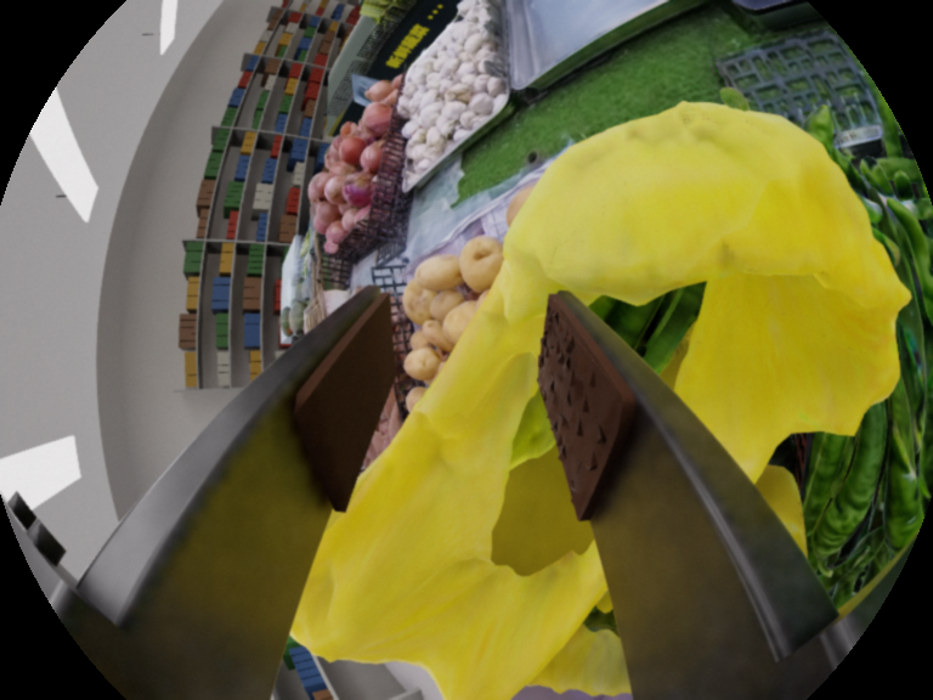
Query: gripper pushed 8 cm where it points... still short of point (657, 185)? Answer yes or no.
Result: no
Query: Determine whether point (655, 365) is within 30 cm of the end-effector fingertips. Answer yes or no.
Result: yes
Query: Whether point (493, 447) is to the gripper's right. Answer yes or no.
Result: yes
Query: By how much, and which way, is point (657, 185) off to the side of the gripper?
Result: right: 6.6 cm
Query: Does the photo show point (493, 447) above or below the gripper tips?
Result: below
